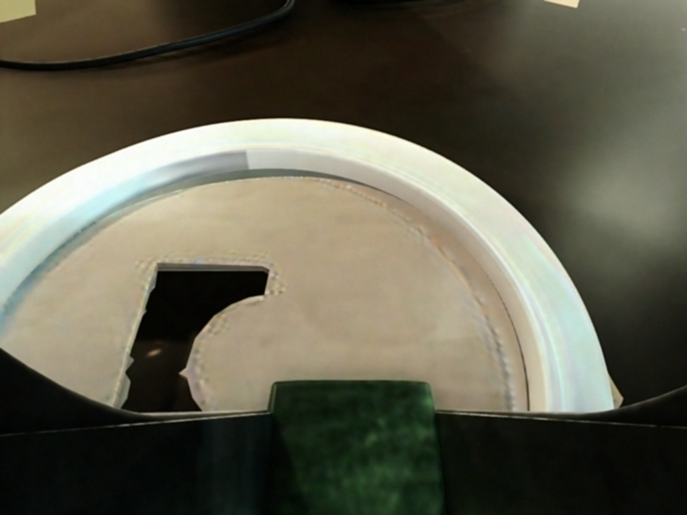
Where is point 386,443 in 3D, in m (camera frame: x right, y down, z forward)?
(0.007, 0.031, 0.090)

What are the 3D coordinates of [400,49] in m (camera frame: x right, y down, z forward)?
(0.028, -0.104, 0.268)

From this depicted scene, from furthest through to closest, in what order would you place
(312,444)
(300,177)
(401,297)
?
1. (300,177)
2. (401,297)
3. (312,444)

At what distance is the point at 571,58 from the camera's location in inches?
10.44

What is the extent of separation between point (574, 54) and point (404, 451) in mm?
246

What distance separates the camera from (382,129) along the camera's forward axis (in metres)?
0.228

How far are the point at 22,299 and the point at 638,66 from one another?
280mm

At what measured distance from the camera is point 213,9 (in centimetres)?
29.1

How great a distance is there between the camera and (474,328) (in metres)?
0.146

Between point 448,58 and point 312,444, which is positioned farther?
point 448,58

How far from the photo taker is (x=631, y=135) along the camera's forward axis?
0.228 metres

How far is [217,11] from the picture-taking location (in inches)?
11.40

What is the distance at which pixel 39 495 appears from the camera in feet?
0.086

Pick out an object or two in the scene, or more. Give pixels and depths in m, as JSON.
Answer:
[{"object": "long cable", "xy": [123, 59], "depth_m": 0.247}]

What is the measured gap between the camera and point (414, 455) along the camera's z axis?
8.8 centimetres

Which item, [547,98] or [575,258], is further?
[547,98]

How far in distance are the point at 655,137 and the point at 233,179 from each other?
17.7 centimetres

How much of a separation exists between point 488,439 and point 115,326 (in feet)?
0.373
